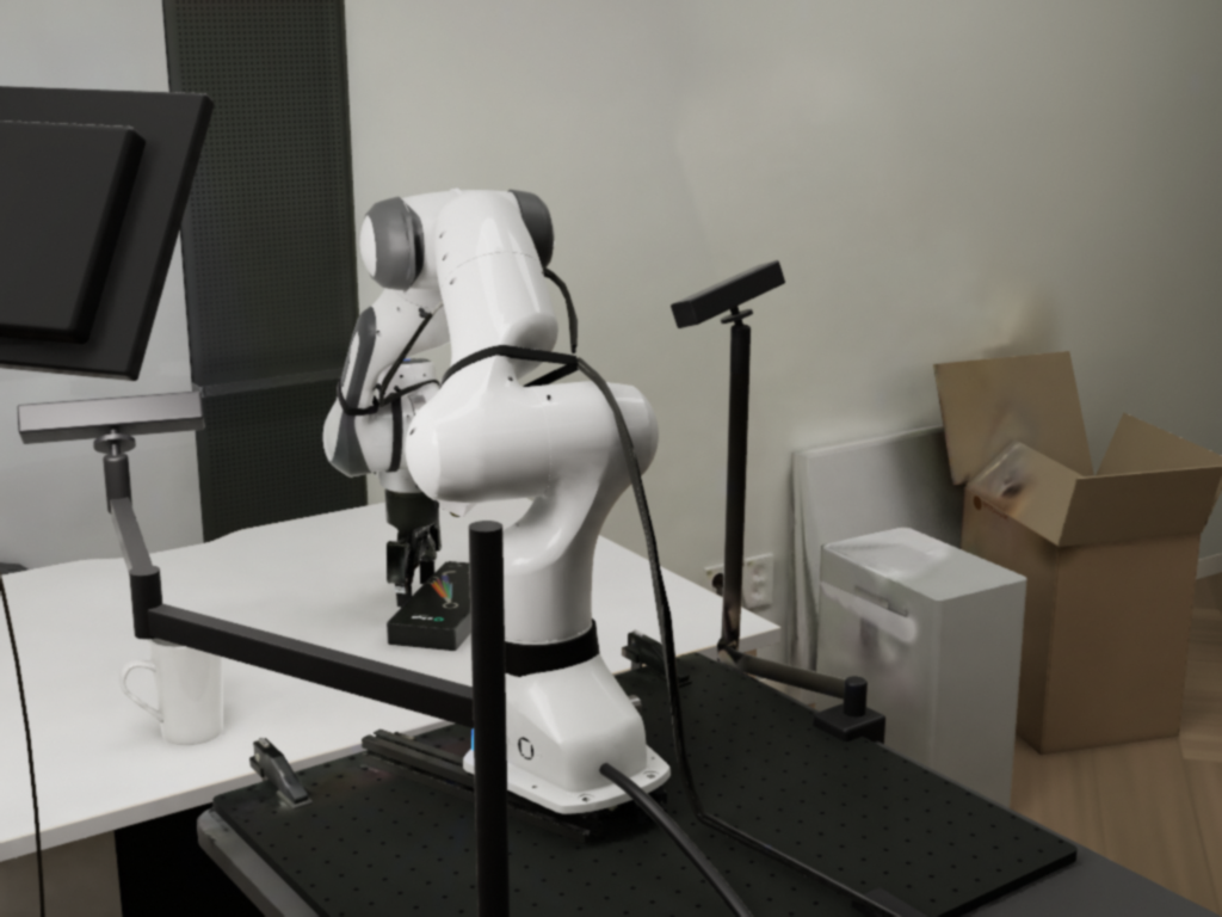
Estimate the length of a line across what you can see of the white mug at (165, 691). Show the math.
Actual size ≈ 11.3 cm
Edge pixels: (122, 691), (222, 691)
Apparent size = 222 - 122 = 100 px
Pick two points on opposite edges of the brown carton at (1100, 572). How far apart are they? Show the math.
Actual size ≈ 89.3 cm
Edge pixels: (1068, 351), (1125, 743)
Apparent size = sqrt((1125 - 1068)^2 + (743 - 351)^2) = 396 px
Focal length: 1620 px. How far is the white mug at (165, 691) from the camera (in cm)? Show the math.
Depth = focal length * actual size / apparent size = 1620 * 11.3 / 100 = 183.1 cm
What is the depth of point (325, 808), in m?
1.657
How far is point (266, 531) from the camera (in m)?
2.609
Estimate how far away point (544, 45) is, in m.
3.023
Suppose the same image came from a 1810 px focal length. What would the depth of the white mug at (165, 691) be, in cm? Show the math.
Depth = focal length * actual size / apparent size = 1810 * 11.3 / 100 = 204.5 cm
